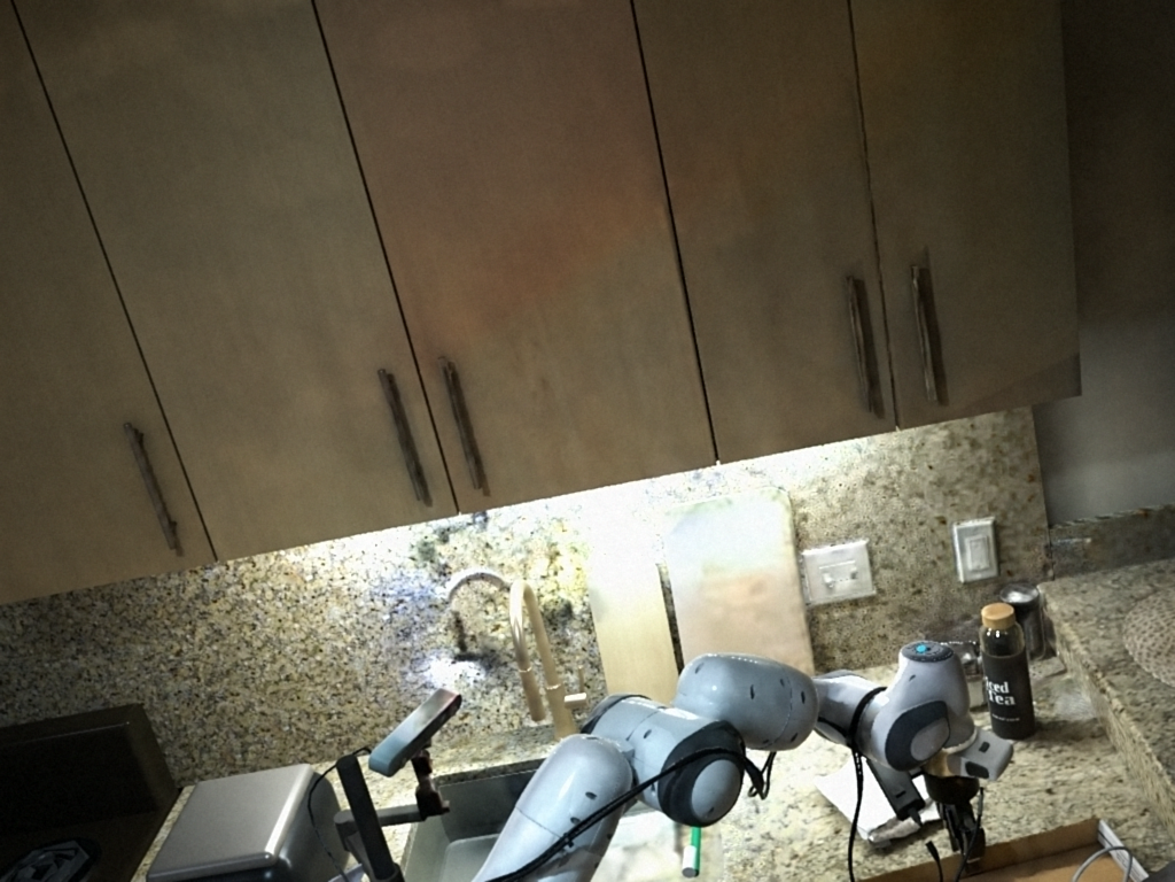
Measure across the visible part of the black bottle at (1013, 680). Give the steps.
Actual span ≈ 7.0 cm
Endpoints: (985, 684), (1030, 678)
Span in the image = sqrt((1030 - 985)^2 + (684 - 678)^2) = 45 px
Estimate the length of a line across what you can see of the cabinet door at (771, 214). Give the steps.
Actual span ≈ 27.1 cm
Endpoints: (677, 232), (869, 197)
Span in the image = sqrt((869 - 677)^2 + (232 - 197)^2) = 195 px
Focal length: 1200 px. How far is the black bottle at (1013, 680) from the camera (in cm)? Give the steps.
Distance from the camera = focal length * actual span / span in the image = 1200 * 7.0 / 45 = 186.7 cm
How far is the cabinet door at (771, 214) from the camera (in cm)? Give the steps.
Distance from the camera = focal length * actual span / span in the image = 1200 * 27.1 / 195 = 166.8 cm
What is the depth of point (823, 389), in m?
1.771
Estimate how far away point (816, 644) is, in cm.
226.1
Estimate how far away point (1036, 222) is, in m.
1.674
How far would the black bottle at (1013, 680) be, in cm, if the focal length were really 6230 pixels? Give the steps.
Distance from the camera = focal length * actual span / span in the image = 6230 * 7.0 / 45 = 969.1 cm
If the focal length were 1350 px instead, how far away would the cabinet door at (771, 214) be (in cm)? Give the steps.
Distance from the camera = focal length * actual span / span in the image = 1350 * 27.1 / 195 = 187.6 cm
